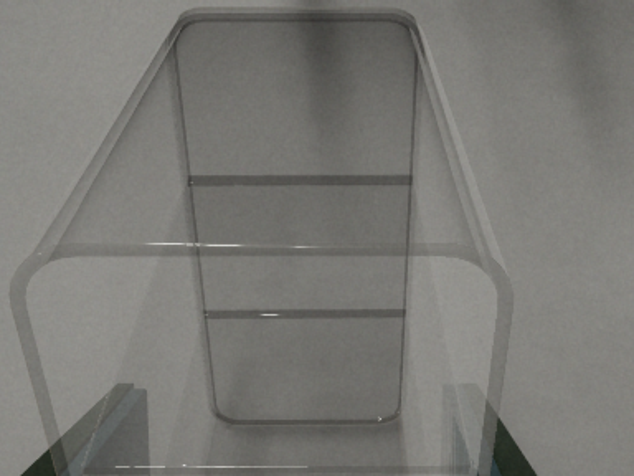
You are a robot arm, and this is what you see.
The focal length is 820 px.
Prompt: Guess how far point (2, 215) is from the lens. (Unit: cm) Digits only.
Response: 28.4

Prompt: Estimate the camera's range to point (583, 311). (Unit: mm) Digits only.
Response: 263

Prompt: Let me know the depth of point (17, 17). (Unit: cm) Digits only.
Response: 32.1

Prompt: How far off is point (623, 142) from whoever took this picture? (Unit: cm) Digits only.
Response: 29.0

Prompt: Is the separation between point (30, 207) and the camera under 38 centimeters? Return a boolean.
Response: true

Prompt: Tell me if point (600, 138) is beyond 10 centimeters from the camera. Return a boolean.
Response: true

